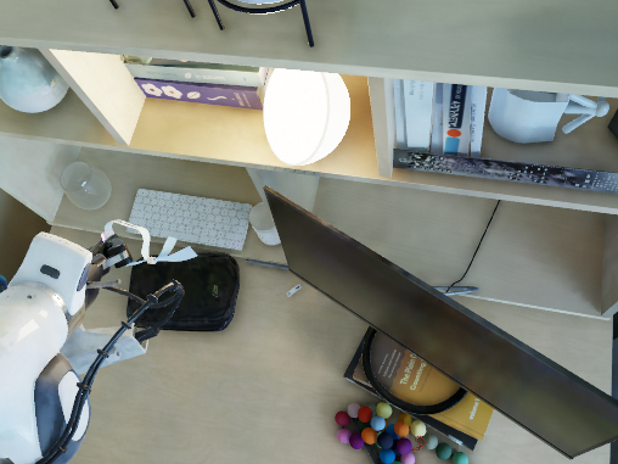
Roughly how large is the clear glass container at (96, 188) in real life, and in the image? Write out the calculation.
Actual span ≈ 11.7 cm
Opposite edges: (67, 167), (104, 204)
Apparent span = √((104 − 67)² + (204 − 167)²) = 52 px
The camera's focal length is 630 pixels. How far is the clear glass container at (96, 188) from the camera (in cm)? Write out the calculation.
Depth = focal length × actual span ÷ apparent span = 630 × 11.7 ÷ 52 = 141.8 cm
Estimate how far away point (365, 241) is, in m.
1.315
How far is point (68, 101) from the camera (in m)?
1.013
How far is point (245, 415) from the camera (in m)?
1.231
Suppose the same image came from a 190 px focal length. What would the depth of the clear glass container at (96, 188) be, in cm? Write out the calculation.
Depth = focal length × actual span ÷ apparent span = 190 × 11.7 ÷ 52 = 42.8 cm
